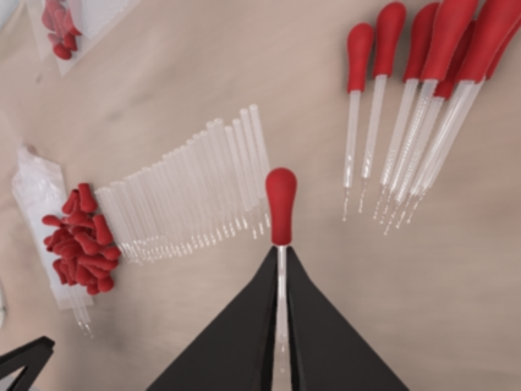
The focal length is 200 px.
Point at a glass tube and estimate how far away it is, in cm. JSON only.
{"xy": [190, 194], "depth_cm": 18.2}
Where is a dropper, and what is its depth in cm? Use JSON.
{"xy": [451, 10], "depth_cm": 8.9}
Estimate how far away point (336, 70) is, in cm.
13.3
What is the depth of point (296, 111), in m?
0.15
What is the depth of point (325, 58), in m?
0.13
